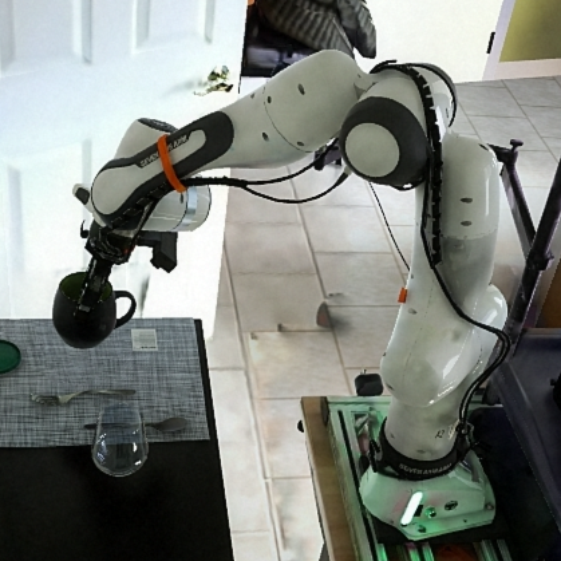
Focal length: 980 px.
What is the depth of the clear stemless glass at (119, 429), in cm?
155.7
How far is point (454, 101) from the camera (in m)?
1.26
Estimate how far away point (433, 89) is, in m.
1.21
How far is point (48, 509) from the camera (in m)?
1.52
